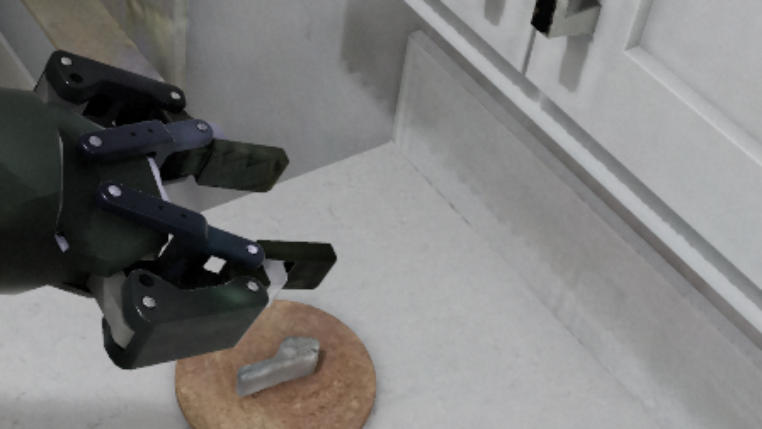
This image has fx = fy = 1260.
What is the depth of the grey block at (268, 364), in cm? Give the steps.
True span ≈ 7.9 cm
Edge pixels: (236, 375), (317, 349)
Span in the image = √((317 - 236)² + (375 - 349)²) = 85 px
Distance = focal length · true span / span in the image = 1260 · 7.9 / 85 = 117.1 cm
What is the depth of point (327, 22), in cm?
149.4
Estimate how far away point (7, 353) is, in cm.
116.5
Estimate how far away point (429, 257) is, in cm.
129.6
